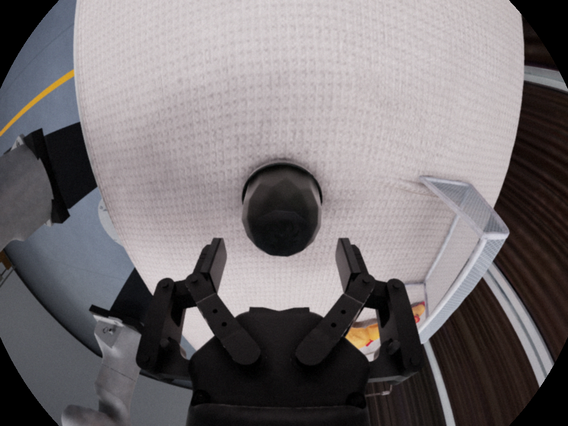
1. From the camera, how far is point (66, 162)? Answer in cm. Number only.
22.9
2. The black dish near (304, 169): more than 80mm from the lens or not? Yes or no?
Yes
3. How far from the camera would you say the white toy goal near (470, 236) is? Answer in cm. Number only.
19.6
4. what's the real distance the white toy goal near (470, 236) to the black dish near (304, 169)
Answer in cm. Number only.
22.7
